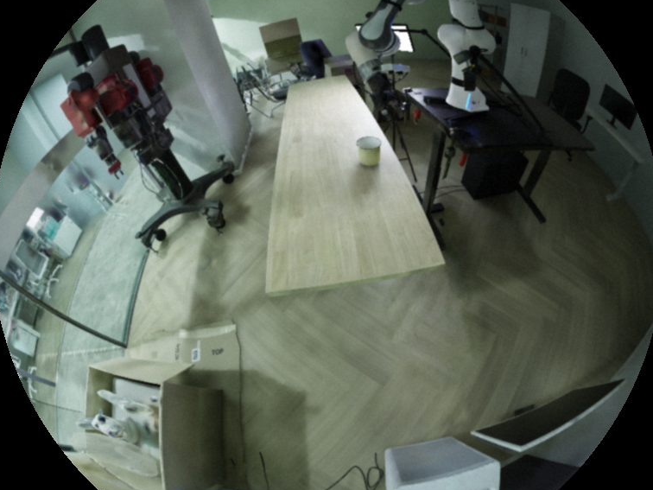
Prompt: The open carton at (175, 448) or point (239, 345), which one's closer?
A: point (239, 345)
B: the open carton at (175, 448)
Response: B

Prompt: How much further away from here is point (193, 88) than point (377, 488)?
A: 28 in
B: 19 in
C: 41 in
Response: A

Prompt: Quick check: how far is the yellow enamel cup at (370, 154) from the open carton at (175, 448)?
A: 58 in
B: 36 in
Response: A

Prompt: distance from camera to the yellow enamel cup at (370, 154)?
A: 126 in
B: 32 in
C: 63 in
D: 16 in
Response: B

